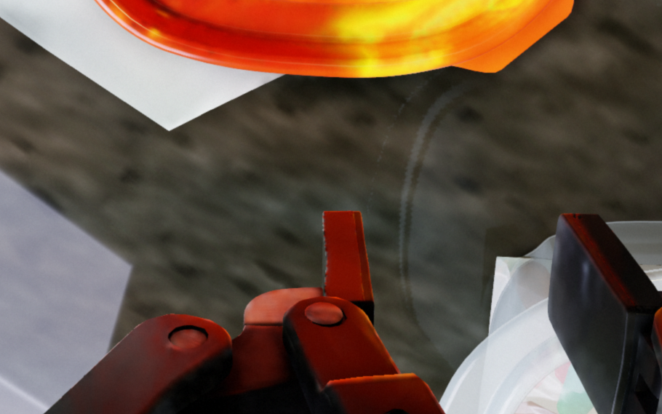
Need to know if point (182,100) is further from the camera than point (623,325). Yes.
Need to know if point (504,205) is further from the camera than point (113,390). Yes.
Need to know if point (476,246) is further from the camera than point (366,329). Yes.
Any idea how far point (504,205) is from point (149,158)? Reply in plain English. Around 11.9 cm.
